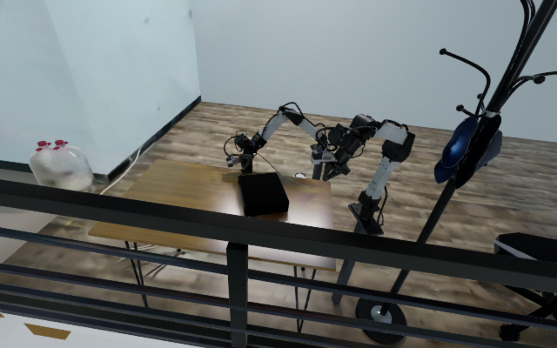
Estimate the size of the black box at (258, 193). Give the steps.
True size: about 21.8 cm
Edges: (240, 196), (284, 190)
Apparent size = sqrt((284 - 240)^2 + (196 - 190)^2) = 44 px
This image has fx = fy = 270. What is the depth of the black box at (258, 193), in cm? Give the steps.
Distance from the camera = focal length * true size / apparent size = 270 * 21.8 / 44 = 133.8 cm
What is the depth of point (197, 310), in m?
1.612
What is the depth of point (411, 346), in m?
1.529
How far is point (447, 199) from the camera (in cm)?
109.2
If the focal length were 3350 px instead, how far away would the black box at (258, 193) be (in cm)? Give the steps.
Distance from the camera = focal length * true size / apparent size = 3350 * 21.8 / 44 = 1659.8 cm
